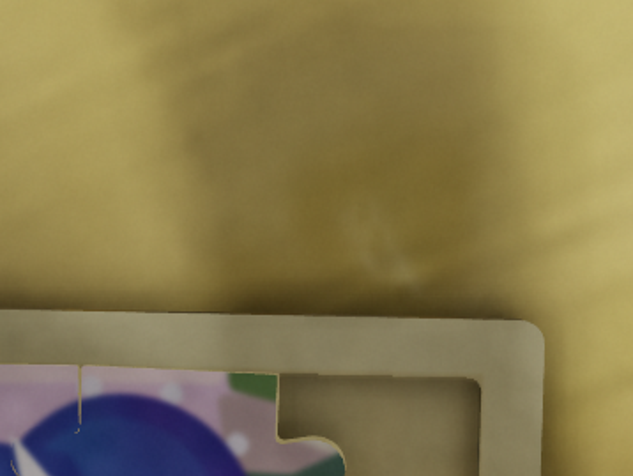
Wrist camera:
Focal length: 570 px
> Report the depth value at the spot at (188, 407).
~8.4 cm
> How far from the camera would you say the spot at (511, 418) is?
~7.9 cm
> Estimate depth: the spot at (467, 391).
~8.2 cm
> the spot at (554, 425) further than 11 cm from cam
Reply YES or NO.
NO
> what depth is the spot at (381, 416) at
~8.3 cm
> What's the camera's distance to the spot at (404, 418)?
~8.3 cm
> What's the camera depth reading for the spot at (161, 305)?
~9.0 cm
